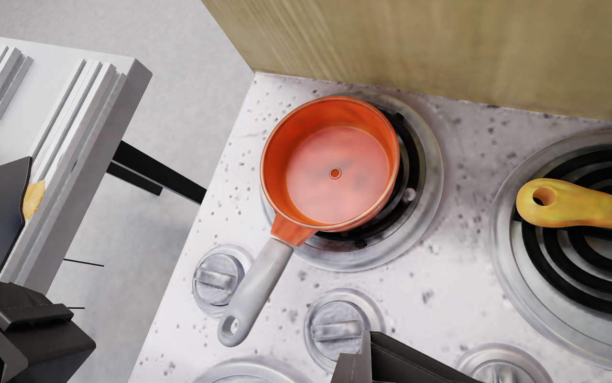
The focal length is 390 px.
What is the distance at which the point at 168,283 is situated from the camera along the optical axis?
39.54 inches

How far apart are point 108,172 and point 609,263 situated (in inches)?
38.10

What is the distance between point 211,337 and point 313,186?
0.432 ft

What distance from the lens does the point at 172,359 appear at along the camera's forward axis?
0.28 metres

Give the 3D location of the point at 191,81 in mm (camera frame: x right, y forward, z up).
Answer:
(-356, 1202, 343)

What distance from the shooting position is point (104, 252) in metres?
1.10

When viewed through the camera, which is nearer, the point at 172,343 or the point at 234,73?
the point at 172,343

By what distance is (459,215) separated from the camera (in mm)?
252

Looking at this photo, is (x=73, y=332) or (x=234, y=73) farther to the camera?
(x=234, y=73)

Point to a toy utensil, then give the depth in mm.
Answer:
(568, 201), 202 mm

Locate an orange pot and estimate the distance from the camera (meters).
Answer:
(324, 149), 0.272 meters

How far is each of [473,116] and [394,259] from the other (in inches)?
4.51

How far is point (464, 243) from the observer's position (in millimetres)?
246

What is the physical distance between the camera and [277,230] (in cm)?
23.4

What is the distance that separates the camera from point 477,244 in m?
0.24

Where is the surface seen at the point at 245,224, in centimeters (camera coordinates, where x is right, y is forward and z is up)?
(-4.7, 29.9, -2.5)

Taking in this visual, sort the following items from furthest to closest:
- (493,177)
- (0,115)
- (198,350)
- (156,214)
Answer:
(156,214) → (0,115) → (198,350) → (493,177)

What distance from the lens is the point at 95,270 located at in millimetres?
1089

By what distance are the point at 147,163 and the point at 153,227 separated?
445 mm
